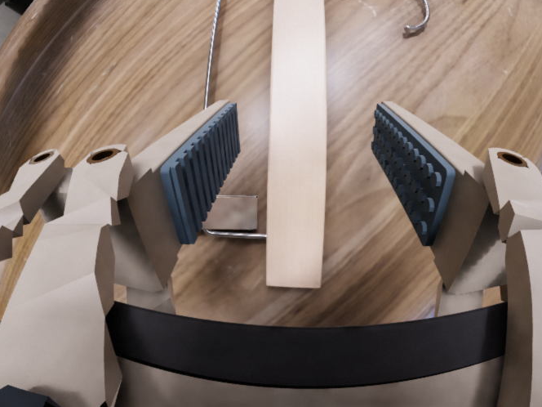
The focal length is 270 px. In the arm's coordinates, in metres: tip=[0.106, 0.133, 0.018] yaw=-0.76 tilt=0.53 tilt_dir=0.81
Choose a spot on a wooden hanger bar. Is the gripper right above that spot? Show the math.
Wooden hanger bar: pixel (298, 131)
Going straight down, the gripper lands at: (304, 138)
Gap right in the picture ≈ -0.002 m
Gap up in the picture ≈ 0.004 m
Picture right, in the arm's axes = (cos(yaw), sin(yaw)) = (cos(-0.76), sin(-0.76)) = (0.725, -0.689)
Picture up, in the arm's axes = (-sin(yaw), cos(yaw)) = (0.689, 0.725)
Move = gap right * picture right + gap up * picture up = -0.002 * (0.725, -0.689) + 0.004 * (0.689, 0.725) = (0.001, 0.004) m
New position = tip + move = (0.106, 0.133) + (0.001, 0.004) = (0.107, 0.137) m
Length of the move = sqrt(0.001^2 + 0.004^2) = 0.004 m
Lined up (within 0.02 m)? 0.004 < 0.02, so yes
